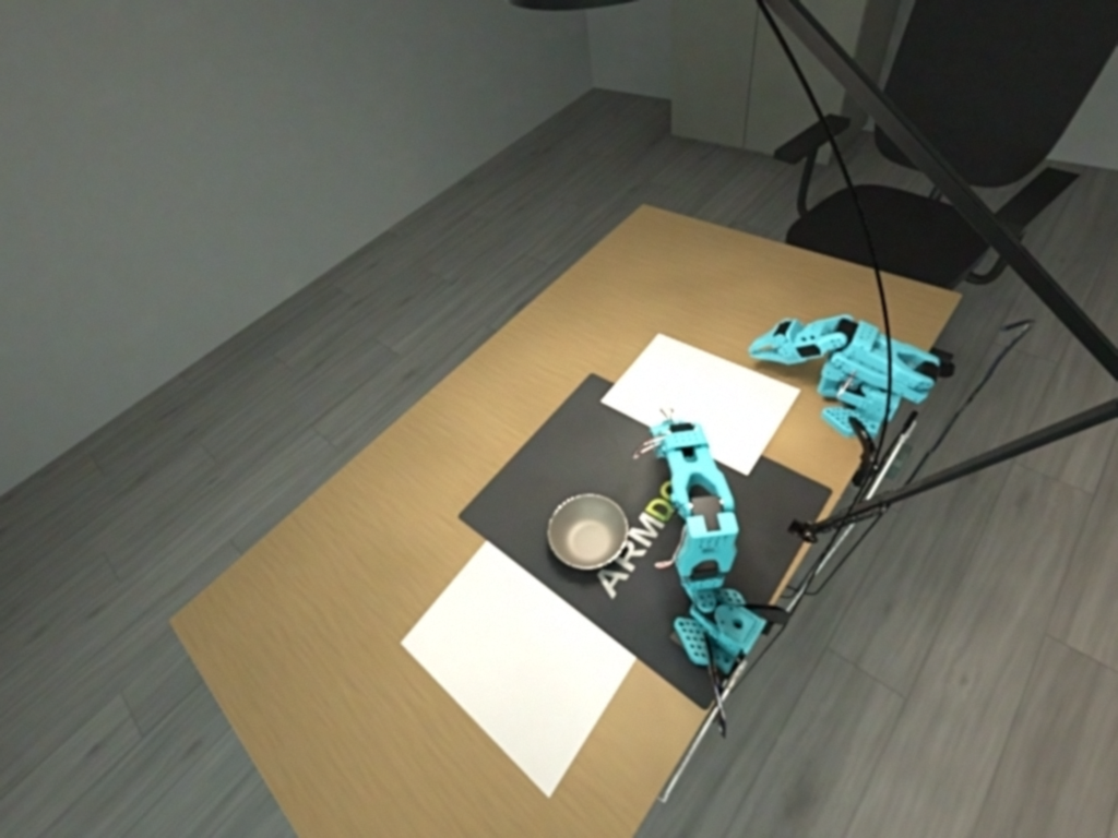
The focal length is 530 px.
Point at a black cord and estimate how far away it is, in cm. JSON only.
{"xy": [982, 383], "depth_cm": 62.9}
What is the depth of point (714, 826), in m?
1.17
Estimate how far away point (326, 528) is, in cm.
93.5
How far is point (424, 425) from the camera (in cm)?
104.6
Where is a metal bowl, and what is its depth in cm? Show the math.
Location: (595, 536)
Opposite edges: (560, 559), (615, 504)
Size in pixels = √((615 − 560)² + (559 − 504)²) = 78 px
True size ≈ 12.1 cm
Distance = focal length × true size / size in pixels = 530 × 12.1 / 78 = 82.2 cm
